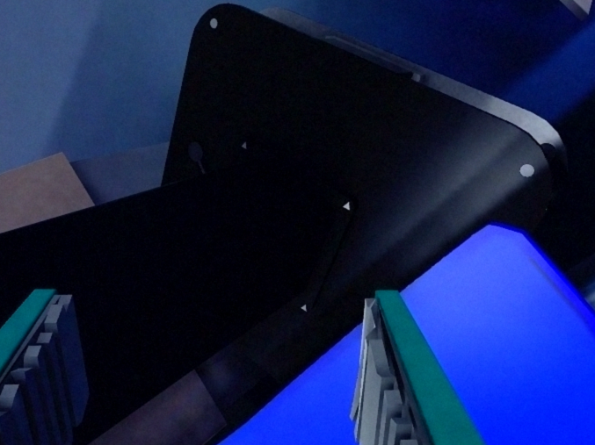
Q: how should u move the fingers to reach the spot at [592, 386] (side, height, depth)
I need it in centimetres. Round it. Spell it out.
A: Right: eleven centimetres, down: five centimetres, forward: four centimetres.
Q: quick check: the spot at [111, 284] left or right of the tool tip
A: Left.
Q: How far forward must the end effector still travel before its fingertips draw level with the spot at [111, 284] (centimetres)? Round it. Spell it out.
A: Twenty-six centimetres.
